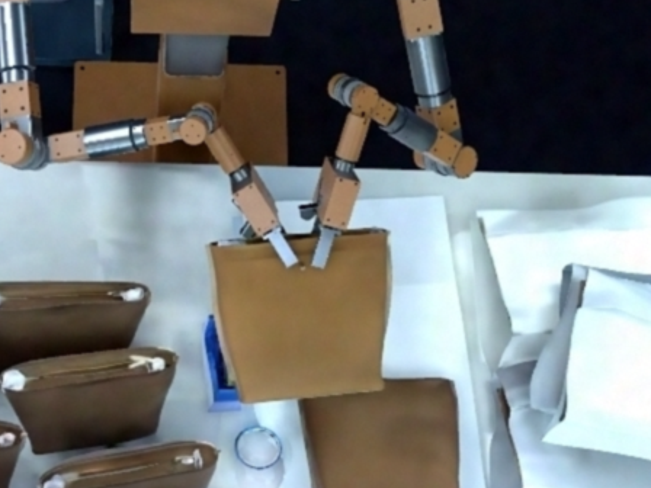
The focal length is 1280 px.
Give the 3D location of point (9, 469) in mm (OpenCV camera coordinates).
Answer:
(-583, 419, 2307)

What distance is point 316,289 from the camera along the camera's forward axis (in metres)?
2.271

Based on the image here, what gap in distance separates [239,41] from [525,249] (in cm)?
135.3

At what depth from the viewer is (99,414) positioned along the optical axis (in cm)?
236.5

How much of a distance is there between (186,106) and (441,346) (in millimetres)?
755

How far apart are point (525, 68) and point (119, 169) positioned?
1547mm

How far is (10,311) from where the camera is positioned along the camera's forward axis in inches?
90.10

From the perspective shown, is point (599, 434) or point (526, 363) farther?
point (526, 363)

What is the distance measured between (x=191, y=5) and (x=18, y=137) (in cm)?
43.2

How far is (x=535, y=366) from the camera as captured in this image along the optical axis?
2.628 meters

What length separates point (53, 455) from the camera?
2.506 metres

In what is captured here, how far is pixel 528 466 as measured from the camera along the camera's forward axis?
2.495 metres

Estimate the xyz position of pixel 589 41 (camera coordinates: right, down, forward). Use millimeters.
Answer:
(767, -595, 3891)

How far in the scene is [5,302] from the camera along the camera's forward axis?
2309 millimetres

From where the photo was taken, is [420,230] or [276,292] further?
[420,230]

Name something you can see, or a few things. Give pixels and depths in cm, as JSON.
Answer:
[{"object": "white package", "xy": [632, 356], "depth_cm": 241.8}, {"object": "brown leather handbag", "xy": [294, 324], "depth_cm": 226.7}]

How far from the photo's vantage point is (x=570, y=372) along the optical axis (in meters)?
2.393

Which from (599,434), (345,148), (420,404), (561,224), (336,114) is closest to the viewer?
(345,148)
